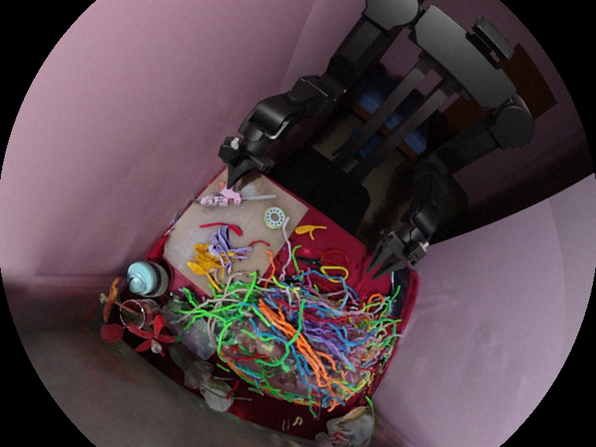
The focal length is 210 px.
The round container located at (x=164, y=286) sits 38 centimetres from the camera.
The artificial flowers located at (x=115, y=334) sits 20 centimetres from the camera.
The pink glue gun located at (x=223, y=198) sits 50 centimetres from the camera.
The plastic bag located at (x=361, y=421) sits 36 centimetres from the camera.
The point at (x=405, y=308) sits 60 centimetres from the camera.
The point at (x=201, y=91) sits 26 centimetres from the camera.
